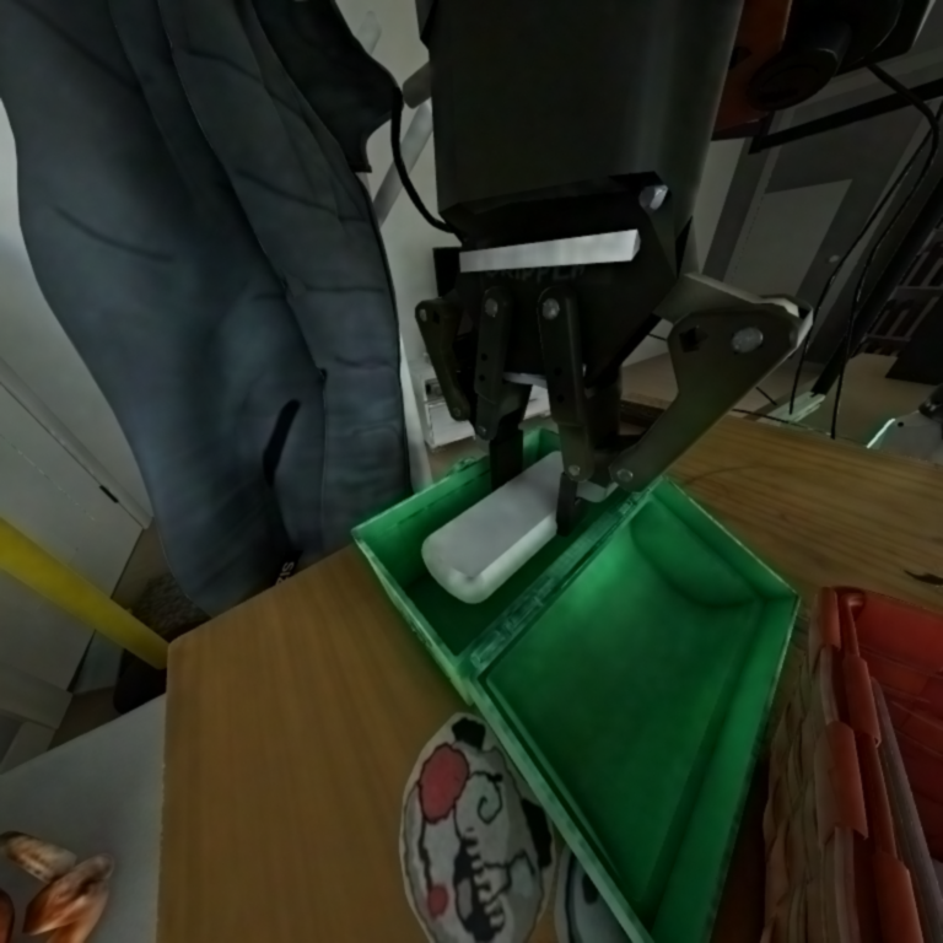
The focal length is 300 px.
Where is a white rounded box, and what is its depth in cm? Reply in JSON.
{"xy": [516, 527], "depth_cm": 13.6}
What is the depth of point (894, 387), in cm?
85.4
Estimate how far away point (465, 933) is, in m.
0.086
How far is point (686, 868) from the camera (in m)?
0.081
